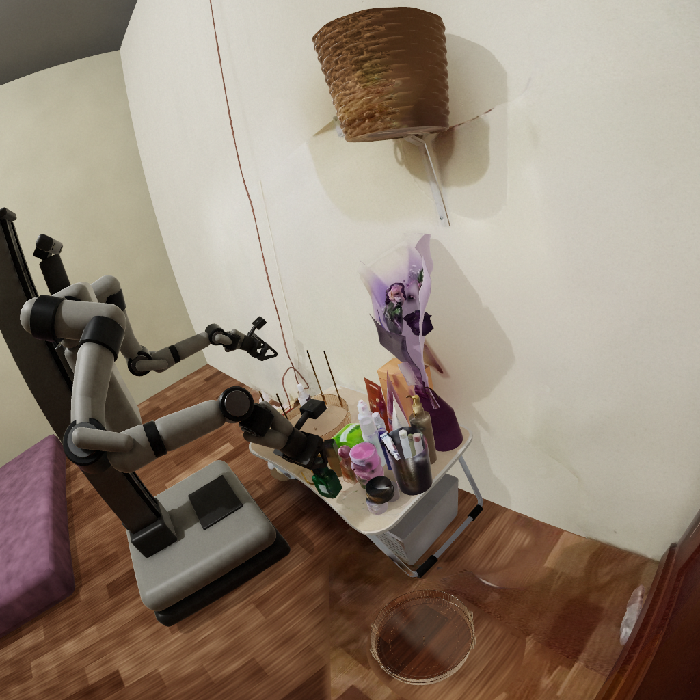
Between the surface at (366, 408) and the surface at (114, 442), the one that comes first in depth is the surface at (114, 442).
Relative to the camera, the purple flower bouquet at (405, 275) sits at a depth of 34 inches.
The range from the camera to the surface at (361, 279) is 39 inches.
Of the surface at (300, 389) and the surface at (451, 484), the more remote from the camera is the surface at (300, 389).
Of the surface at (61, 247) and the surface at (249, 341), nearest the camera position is the surface at (61, 247).
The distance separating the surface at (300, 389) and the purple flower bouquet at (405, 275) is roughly 20 inches.
